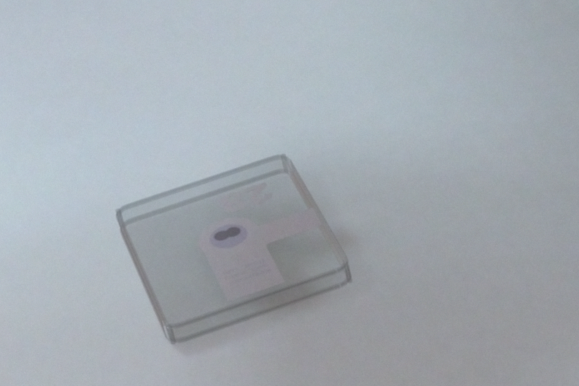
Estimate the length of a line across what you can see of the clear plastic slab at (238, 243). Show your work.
Actual size ≈ 6.6 cm
Edge pixels: (140, 278), (322, 215)
Apparent size = √((322 − 140)² + (278 − 215)²) = 193 px
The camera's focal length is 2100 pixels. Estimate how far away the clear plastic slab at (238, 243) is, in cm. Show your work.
Depth = focal length × actual size ÷ apparent size = 2100 × 6.6 ÷ 193 = 71.8 cm
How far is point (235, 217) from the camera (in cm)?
73.1
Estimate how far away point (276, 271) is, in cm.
70.4
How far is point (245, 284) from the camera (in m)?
0.701
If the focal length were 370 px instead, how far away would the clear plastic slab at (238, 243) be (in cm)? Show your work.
Depth = focal length × actual size ÷ apparent size = 370 × 6.6 ÷ 193 = 12.7 cm
